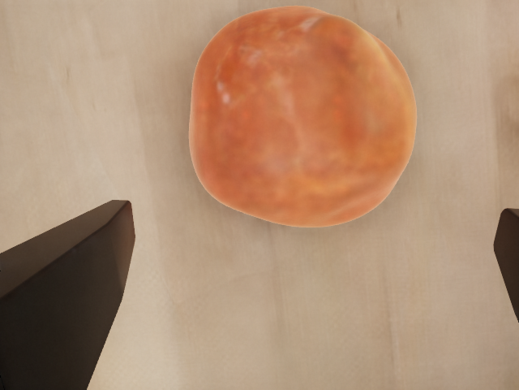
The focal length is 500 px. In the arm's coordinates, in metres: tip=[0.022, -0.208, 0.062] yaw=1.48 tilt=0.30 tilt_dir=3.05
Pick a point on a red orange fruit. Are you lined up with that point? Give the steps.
Red orange fruit: pixel (281, 136)
Going straight down, the gripper lands at: (303, 204)
Error right in the image ≈ -0.007 m
Error up in the image ≈ 0.020 m
Image right, in the arm's axes = (cos(yaw), sin(yaw)) = (cos(1.48), sin(1.48)) = (0.091, 0.996)
Image up, in the arm's axes = (-sin(yaw), cos(yaw)) = (-0.996, 0.091)
Move = error right × image right + error up × image up = -0.007 × (0.091, 0.996) + 0.020 × (-0.996, 0.091) = (-0.021, -0.005) m
Target = tip + move = (0.022, -0.208) + (-0.021, -0.005) = (0.001, -0.213) m
Distance to move = √((-0.021)² + (-0.005)²) = 0.022 m
Lined up (within 0.02 m)? 0.022 ≥ 0.02, so no
